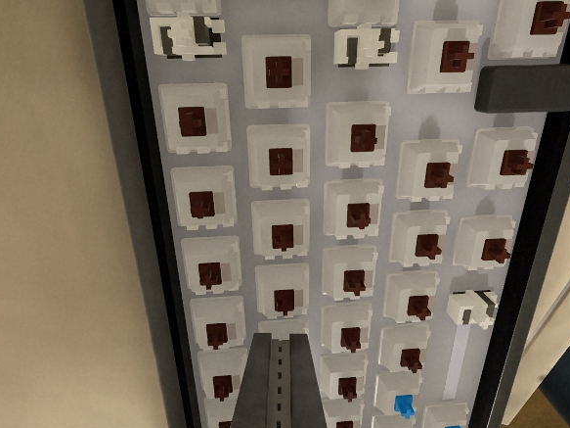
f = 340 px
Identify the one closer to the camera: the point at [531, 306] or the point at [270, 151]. the point at [270, 151]
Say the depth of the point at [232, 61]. 77 mm
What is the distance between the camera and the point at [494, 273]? 104 mm
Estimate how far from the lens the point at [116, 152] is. 77 mm
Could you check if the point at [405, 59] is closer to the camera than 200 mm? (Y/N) Y
